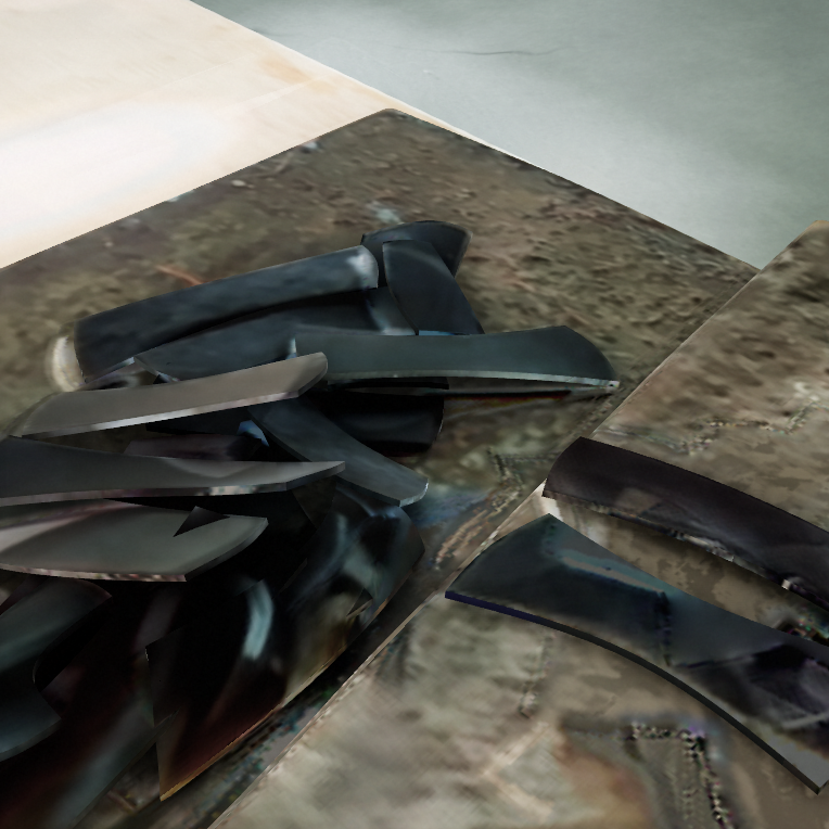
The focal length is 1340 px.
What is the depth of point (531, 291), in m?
0.283
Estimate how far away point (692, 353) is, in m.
0.240
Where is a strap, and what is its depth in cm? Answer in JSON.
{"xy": [485, 353], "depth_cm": 25.3}
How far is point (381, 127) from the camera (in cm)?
33.7
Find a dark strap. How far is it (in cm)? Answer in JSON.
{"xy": [691, 640], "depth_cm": 18.4}
